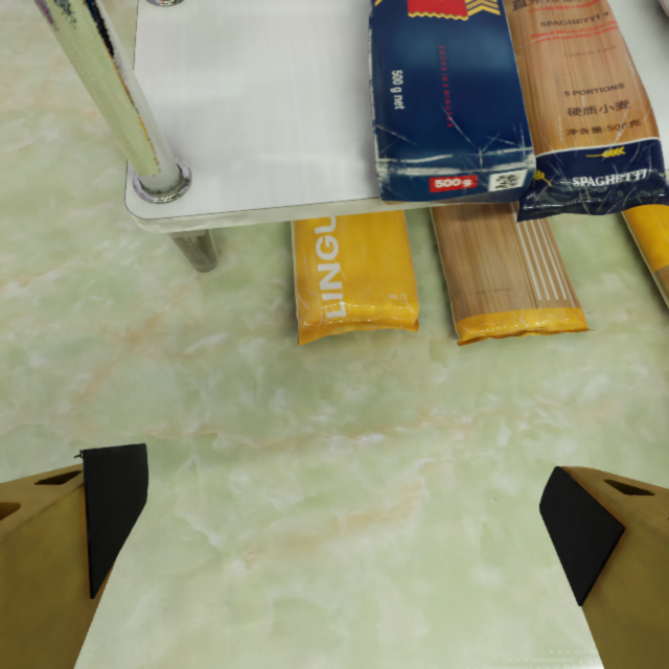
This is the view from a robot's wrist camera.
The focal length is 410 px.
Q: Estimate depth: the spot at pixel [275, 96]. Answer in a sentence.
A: In this image, the depth of the spot at pixel [275, 96] is roughly 24.1 centimeters.
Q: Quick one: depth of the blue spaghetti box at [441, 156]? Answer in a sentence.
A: Seen from the camera, the blue spaghetti box at [441, 156] lies at a depth of 19.2 centimeters.
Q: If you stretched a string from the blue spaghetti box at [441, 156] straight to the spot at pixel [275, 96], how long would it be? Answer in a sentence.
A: Taking depth into account, the blue spaghetti box at [441, 156] and the spot at pixel [275, 96] are 11.3 centimeters apart.
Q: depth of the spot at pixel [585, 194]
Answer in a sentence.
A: From where the picture was taken, the spot at pixel [585, 194] is about 20.2 centimeters away.
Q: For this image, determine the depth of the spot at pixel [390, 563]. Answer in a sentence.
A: The spot at pixel [390, 563] has a depth from the camera of 22.9 centimeters.
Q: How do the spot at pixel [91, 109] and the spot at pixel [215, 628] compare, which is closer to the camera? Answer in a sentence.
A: Of the spot at pixel [215, 628] and the spot at pixel [91, 109], the one nearer the lens is the spot at pixel [215, 628].
